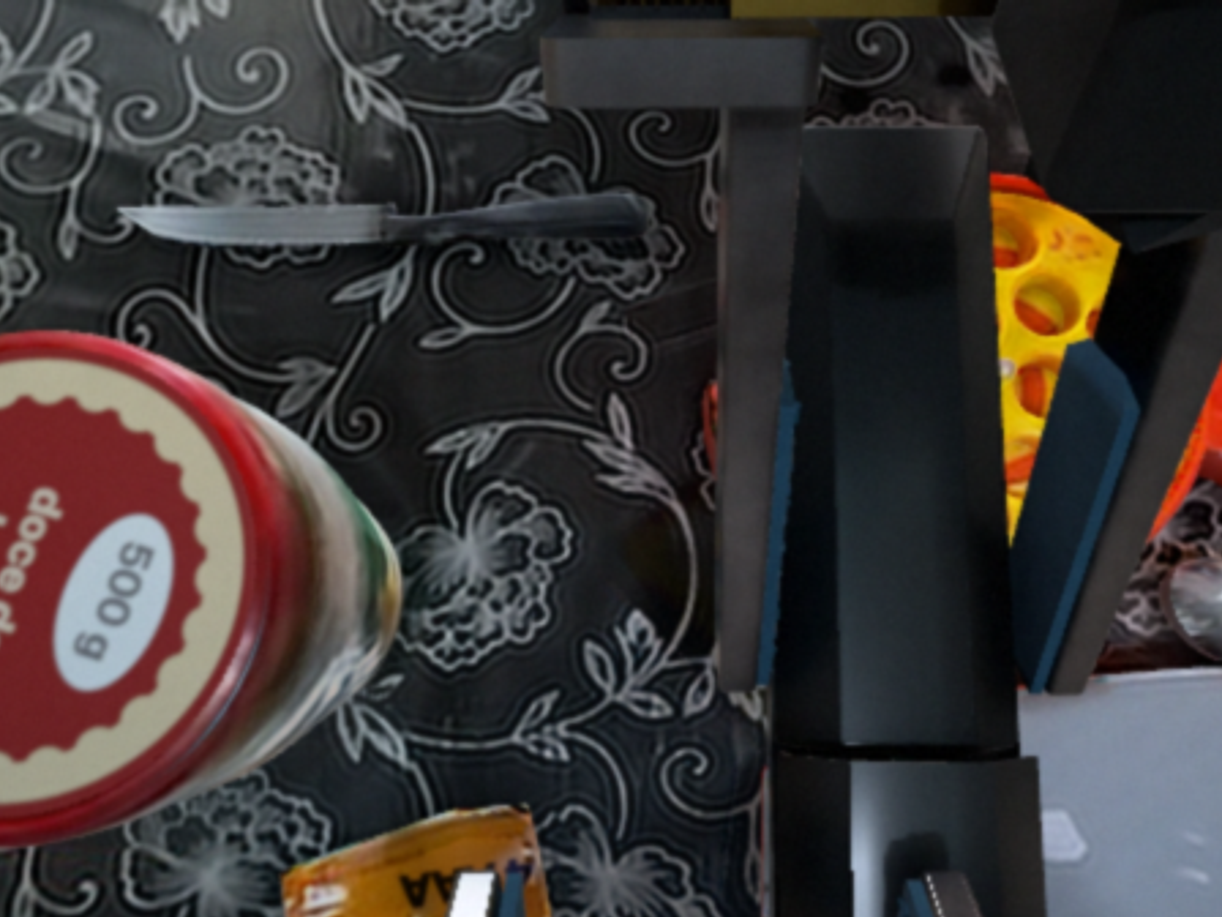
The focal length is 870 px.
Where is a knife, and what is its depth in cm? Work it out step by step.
Position in the image: (590, 208)
Opposite edges: (147, 229), (648, 215)
Size in pixels = sqrt((648 - 147)^2 + (229 - 215)^2) = 501 px
Physical size ≈ 18.6 cm
Depth = focal length * physical size / size in pixels = 870 * 18.6 / 501 = 32.3 cm
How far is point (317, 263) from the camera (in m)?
0.325
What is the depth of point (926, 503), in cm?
14.3
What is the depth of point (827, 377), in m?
0.147
